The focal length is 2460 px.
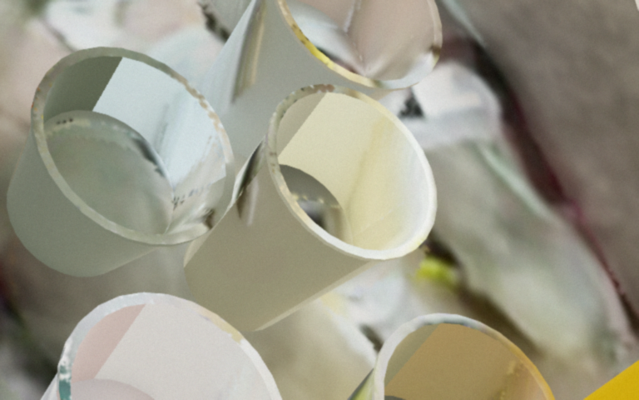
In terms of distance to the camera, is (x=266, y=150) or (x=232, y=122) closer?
(x=266, y=150)

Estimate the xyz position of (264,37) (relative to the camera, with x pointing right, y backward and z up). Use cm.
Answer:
(-2.3, -102.4, 6.7)

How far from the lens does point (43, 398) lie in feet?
2.899

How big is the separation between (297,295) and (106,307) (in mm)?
135

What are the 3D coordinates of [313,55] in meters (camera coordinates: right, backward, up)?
(-0.003, -1.000, 0.059)

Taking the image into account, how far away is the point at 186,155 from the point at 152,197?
22 millimetres

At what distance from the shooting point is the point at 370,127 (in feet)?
3.290

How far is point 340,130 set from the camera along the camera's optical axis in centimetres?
100.7

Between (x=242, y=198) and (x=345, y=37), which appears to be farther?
(x=345, y=37)

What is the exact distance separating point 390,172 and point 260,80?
0.072 meters

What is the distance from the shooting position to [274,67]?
102.4cm

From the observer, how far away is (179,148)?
1.006 meters

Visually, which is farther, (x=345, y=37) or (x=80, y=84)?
(x=345, y=37)

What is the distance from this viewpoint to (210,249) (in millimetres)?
1004

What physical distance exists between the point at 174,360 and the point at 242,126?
174mm

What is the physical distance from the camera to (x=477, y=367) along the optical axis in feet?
3.190

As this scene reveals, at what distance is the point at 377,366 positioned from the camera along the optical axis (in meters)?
0.923
